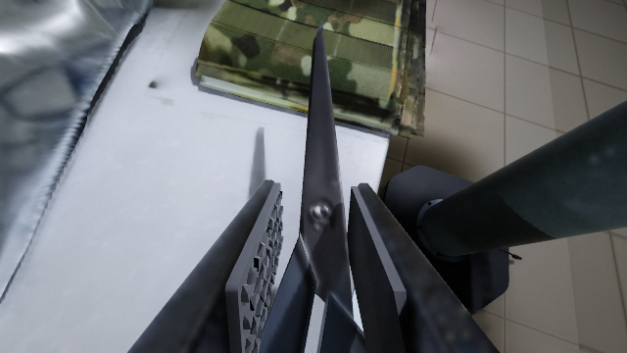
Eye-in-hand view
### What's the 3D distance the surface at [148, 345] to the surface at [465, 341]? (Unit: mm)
Roughly 37 millimetres.

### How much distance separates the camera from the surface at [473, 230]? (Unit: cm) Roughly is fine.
Close to 61 centimetres.

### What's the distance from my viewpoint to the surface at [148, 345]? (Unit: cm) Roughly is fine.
It's 3 centimetres away.

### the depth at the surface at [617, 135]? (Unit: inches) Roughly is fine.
13 inches or so.

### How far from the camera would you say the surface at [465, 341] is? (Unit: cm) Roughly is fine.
Roughly 3 centimetres from the viewpoint.

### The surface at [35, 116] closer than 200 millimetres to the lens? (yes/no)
yes

